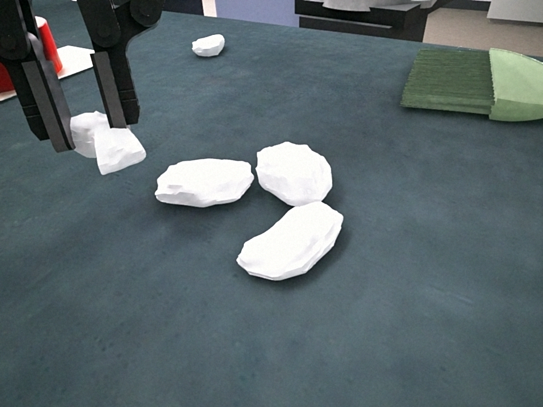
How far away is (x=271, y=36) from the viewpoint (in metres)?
0.470

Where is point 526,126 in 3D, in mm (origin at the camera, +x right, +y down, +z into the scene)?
(177, -54, 264)

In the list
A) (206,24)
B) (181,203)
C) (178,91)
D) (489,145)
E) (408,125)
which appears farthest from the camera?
(206,24)

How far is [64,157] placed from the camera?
0.842ft

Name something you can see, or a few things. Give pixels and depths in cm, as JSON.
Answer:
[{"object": "small white paper scrap", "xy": [212, 43], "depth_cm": 41.0}, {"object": "larger white paper scrap", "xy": [91, 141], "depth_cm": 16.7}, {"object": "small green hand brush", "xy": [513, 92], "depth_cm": 27.2}]

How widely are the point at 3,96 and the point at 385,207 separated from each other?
347 mm

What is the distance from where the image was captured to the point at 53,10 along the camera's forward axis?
2.153 feet

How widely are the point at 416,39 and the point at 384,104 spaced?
0.348 m

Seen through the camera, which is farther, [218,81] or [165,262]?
[218,81]

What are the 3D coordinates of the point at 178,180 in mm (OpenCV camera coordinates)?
(-50, -12, 203)

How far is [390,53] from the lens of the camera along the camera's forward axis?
1.308 ft

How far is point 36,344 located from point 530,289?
0.649ft

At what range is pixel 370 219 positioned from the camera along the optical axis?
0.194 meters

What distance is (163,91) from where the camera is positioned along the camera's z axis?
0.342 metres

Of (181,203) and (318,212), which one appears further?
(181,203)

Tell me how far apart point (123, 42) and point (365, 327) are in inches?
5.99

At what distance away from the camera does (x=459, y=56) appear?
0.345m

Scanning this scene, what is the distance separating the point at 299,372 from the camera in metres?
0.132
